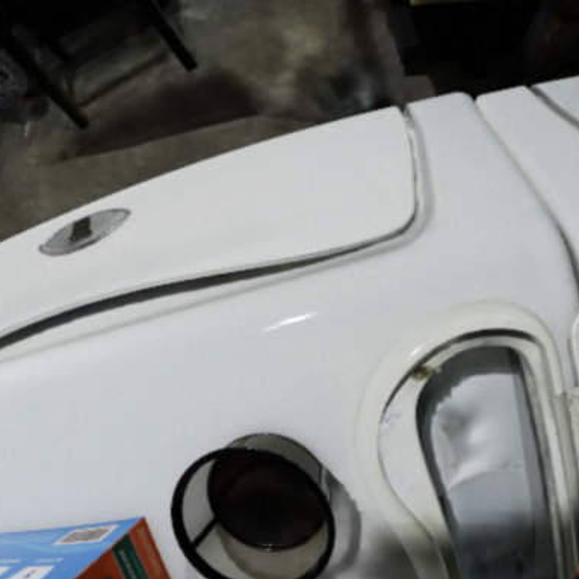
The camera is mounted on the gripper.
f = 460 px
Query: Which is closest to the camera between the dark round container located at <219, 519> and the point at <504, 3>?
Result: The dark round container located at <219, 519>.
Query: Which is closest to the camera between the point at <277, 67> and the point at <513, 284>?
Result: The point at <513, 284>.
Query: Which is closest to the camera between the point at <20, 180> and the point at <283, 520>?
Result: The point at <283, 520>.
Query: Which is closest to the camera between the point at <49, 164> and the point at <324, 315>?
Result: The point at <324, 315>.
